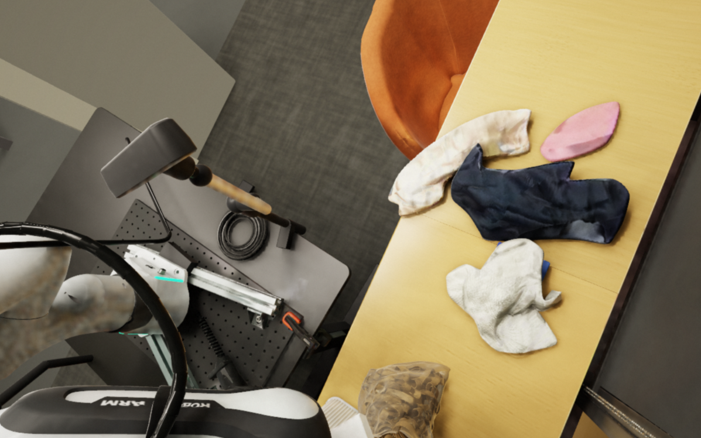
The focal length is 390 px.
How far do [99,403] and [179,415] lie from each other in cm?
6.0

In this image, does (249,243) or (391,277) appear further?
(249,243)

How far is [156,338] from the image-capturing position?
37.43 inches

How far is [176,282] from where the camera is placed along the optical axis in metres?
0.90

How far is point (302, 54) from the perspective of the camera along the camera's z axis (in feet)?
6.57

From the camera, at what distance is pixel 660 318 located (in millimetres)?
642

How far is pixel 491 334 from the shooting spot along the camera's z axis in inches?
30.71

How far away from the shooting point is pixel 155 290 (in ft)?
2.78

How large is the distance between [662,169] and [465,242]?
1.328 ft

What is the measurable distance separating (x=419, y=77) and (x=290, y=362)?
33.73 inches

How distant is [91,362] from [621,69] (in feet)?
4.82

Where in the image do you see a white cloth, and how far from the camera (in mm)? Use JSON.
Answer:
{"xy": [517, 328], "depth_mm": 763}

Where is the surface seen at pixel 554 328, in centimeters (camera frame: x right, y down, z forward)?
(40.3, 21.6, 76.4)

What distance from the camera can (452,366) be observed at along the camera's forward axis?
2.644 feet

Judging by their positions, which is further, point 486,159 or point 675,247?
point 486,159

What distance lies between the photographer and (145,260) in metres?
0.96

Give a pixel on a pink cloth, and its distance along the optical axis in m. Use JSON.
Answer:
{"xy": [567, 146], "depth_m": 0.813}

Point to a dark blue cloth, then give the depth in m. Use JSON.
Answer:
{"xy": [534, 193], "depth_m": 0.776}

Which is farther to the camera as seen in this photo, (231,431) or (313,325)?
(313,325)

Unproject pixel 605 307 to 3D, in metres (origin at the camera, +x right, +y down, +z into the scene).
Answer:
(0.494, 0.171, 0.744)

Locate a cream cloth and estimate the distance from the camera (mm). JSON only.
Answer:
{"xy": [415, 180], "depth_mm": 866}
